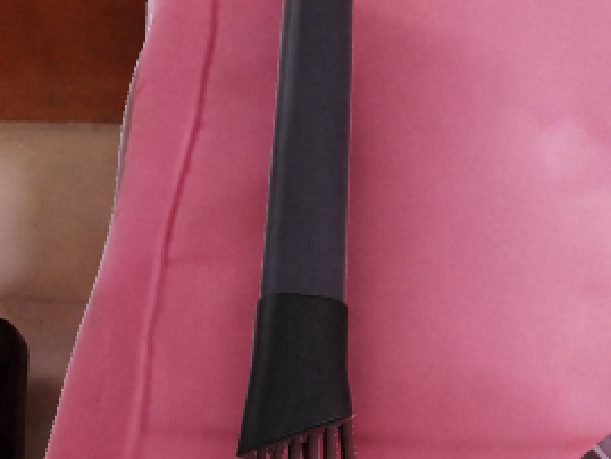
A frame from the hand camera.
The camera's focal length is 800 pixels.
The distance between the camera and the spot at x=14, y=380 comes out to 620 mm.
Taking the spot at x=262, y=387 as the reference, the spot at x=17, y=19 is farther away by 509 mm.
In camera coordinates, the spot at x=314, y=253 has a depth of 195 mm.
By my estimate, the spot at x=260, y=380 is 182 mm from the camera.
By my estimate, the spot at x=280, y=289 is 192 mm from the camera.
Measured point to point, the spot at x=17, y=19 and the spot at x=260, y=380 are 607 mm apart.
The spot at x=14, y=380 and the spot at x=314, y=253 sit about 496 mm from each other.
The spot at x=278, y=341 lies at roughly 185 mm from the camera.
